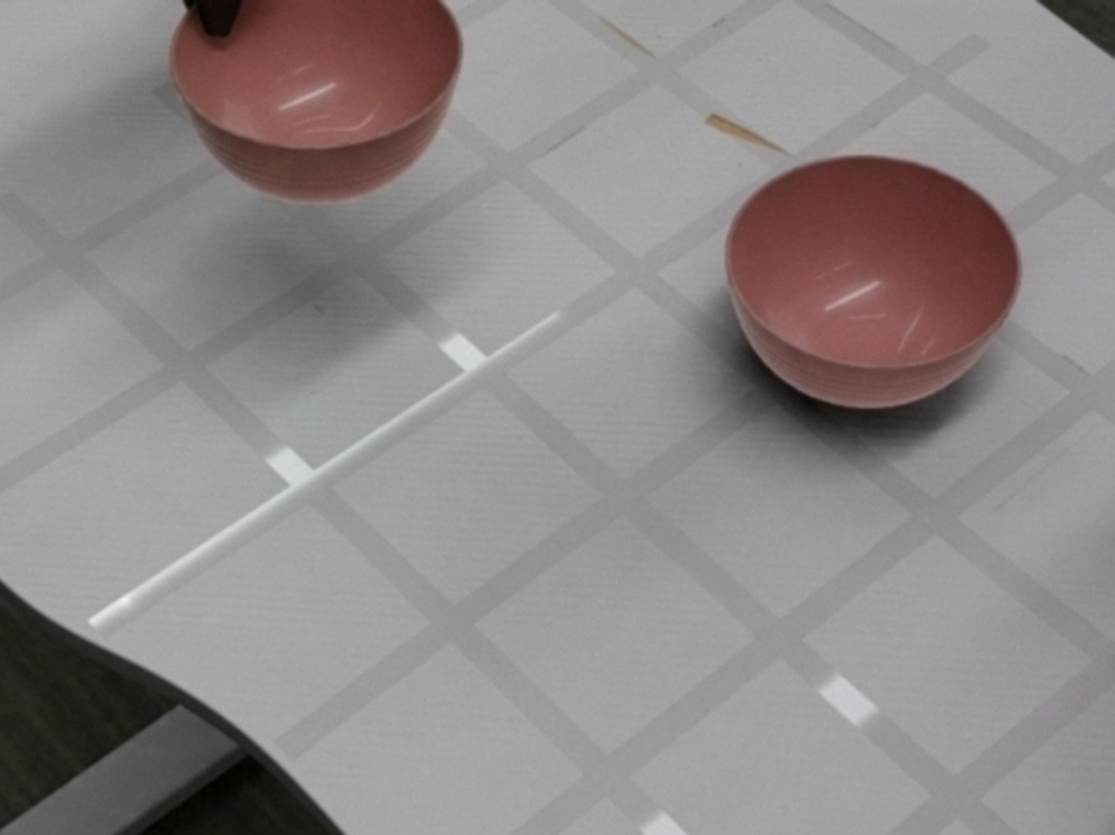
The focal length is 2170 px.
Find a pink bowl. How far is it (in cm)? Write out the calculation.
Location: (922, 244)
Edges: (728, 281), (1020, 281)
Apparent size = 1020 - 728 = 292 px
True size ≈ 11.5 cm
Distance from the camera = focal length · true size / apparent size = 2170 · 11.5 / 292 = 85.5 cm
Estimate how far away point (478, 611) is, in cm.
85.7
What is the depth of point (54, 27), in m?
1.10
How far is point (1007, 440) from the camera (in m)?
0.88
